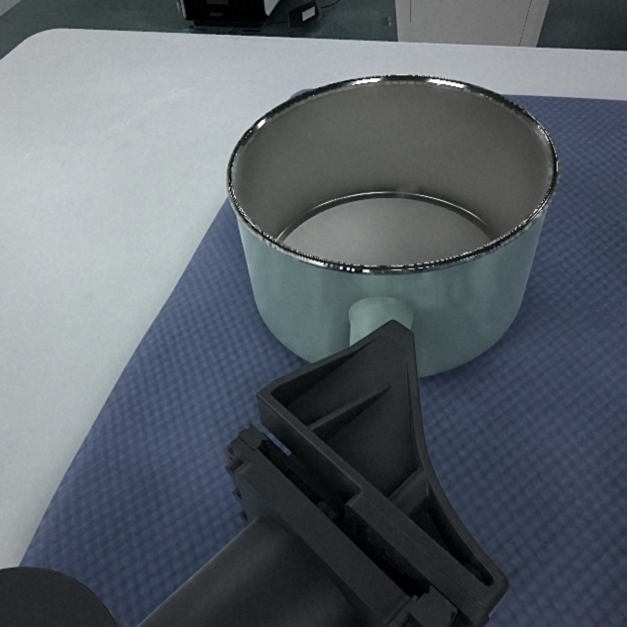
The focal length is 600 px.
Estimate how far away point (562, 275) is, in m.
0.364
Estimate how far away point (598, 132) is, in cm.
44.9
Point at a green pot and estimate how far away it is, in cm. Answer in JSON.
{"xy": [454, 169], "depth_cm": 39.5}
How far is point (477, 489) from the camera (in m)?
0.286
